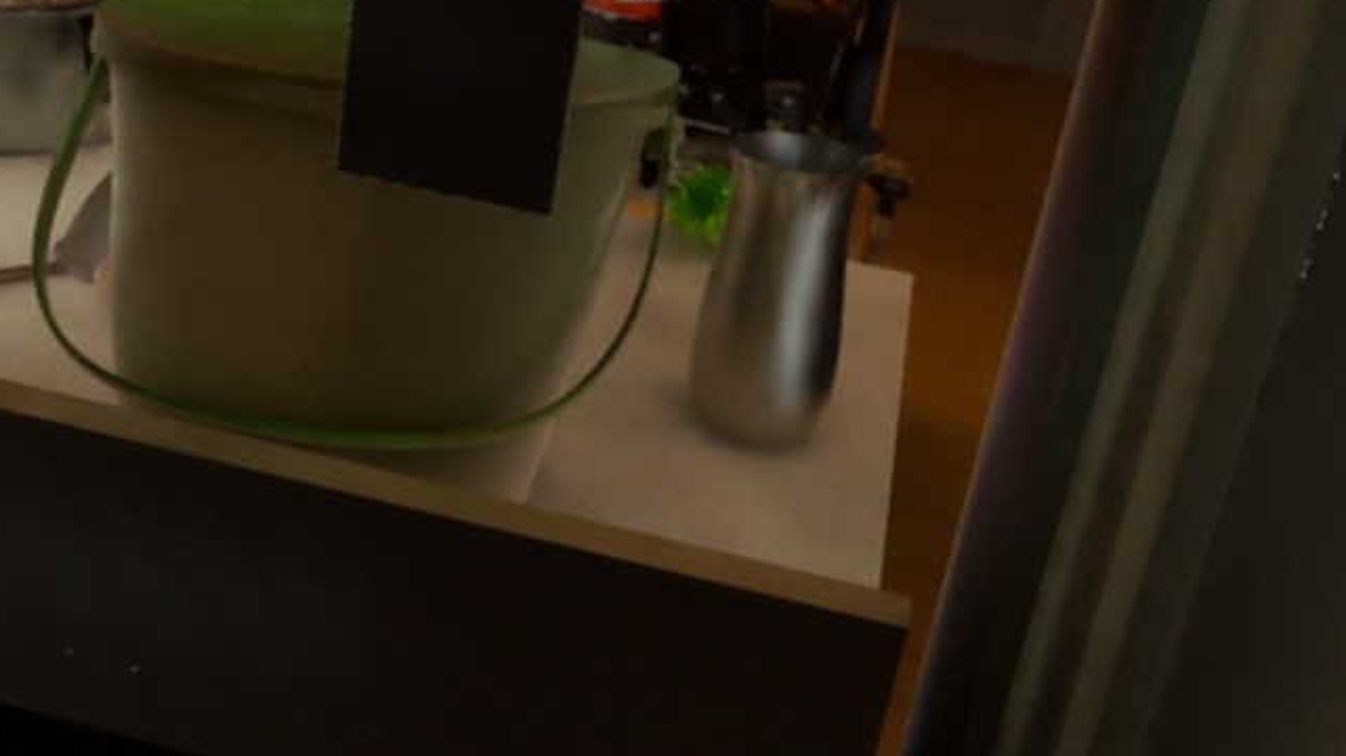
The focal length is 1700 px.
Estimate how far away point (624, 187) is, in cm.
77.7
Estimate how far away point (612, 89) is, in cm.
73.2
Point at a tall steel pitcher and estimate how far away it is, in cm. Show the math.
Pixel: (782, 349)
Edge pixels: (748, 440), (805, 134)
Span in pixels = √((805 - 748)² + (440 - 134)²) = 311 px
Physical span ≈ 17.6 cm
Depth = focal length · physical span / span in pixels = 1700 · 17.6 / 311 = 96.2 cm
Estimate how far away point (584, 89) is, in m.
0.723
